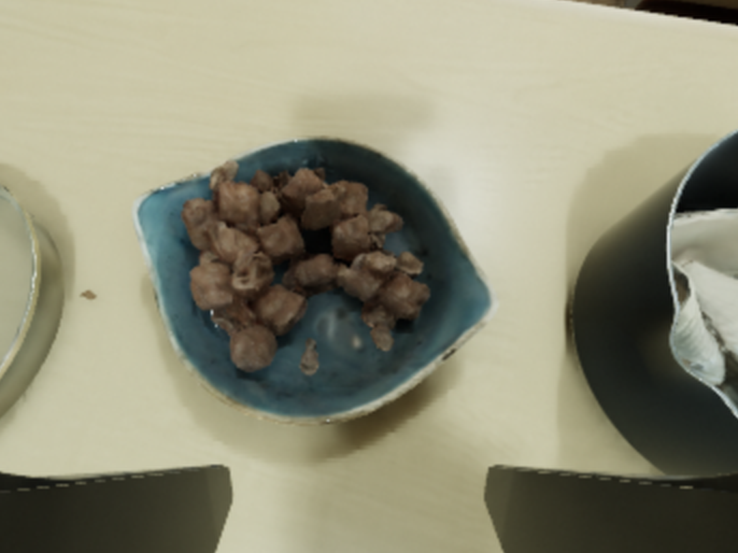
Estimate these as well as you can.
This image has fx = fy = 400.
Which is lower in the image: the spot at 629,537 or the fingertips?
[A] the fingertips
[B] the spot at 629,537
[B] the spot at 629,537
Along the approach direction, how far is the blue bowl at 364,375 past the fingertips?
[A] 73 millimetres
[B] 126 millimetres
[B] 126 millimetres
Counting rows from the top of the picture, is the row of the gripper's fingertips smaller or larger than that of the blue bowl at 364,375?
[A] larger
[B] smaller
[A] larger
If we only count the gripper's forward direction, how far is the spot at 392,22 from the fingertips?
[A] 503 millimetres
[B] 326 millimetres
[B] 326 millimetres
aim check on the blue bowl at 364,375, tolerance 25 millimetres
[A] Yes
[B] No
[B] No
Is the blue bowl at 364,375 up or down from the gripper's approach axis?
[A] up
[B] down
[B] down
